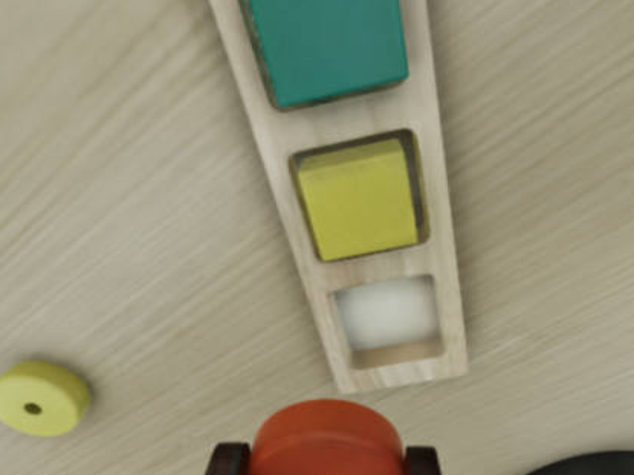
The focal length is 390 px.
> Need the closer of the yellow disc at pixel (35, 391) and pixel (100, 121) to the camera. Answer in a sentence.
Looking at the yellow disc at pixel (35, 391) and pixel (100, 121), the camera sits closer to pixel (100, 121).
> Need the closer of pixel (14, 458) and the yellow block at pixel (370, 194) to the camera. Answer in a sentence.
Looking at pixel (14, 458) and the yellow block at pixel (370, 194), the camera sits closer to the yellow block at pixel (370, 194).
> Need the closer of pixel (58, 364) and pixel (275, 179) to the camera. Answer in a sentence.
Looking at pixel (58, 364) and pixel (275, 179), the camera sits closer to pixel (275, 179).
> Need the closer of pixel (411, 46) and pixel (326, 341) to the camera. Answer in a sentence.
Looking at pixel (411, 46) and pixel (326, 341), the camera sits closer to pixel (411, 46).
> What's the length of the vector from the yellow disc at pixel (35, 391) to the yellow block at pixel (370, 194)? Answer in a sentence.
Taking depth into account, the yellow disc at pixel (35, 391) and the yellow block at pixel (370, 194) are 16.4 cm apart.
> Judge whether pixel (312, 130) lies more than 15 cm away from the camera. (yes/no)
no
